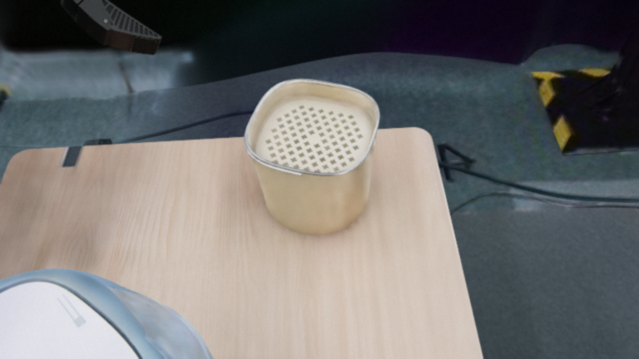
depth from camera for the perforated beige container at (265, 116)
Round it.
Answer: I'd say 0.68 meters.
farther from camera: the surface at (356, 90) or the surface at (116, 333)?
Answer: I'd go with the surface at (356, 90).
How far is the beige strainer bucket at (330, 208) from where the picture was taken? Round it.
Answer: The camera is 0.65 meters from the beige strainer bucket at (330, 208).
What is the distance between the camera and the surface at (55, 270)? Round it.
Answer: 0.40 meters, roughly.
